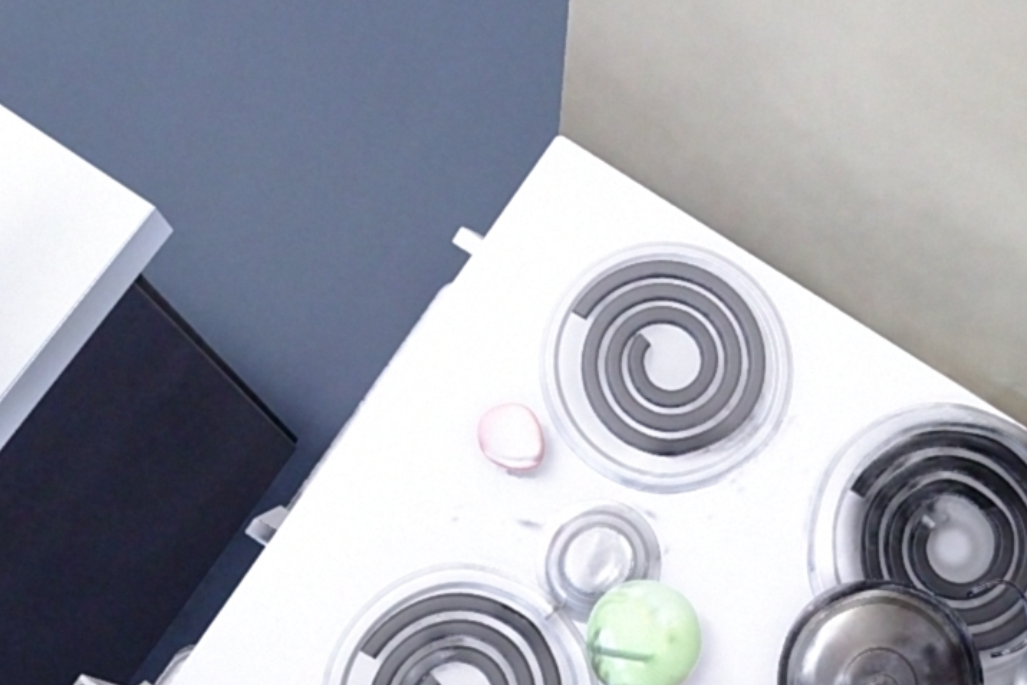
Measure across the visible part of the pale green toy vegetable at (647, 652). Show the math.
Real span ≈ 5.2 cm
Edges: (591, 610), (685, 681)
Span in pixels = √((685 - 591)² + (681 - 610)²) = 118 px
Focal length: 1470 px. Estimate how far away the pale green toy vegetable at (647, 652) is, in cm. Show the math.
Depth = focal length · real span / span in pixels = 1470 · 5.2 / 118 = 64.8 cm
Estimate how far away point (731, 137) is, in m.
0.65
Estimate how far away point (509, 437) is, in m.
0.70
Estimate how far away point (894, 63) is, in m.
0.51
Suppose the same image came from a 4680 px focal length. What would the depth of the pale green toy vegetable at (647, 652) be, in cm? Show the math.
Depth = focal length · real span / span in pixels = 4680 · 5.2 / 118 = 206.2 cm
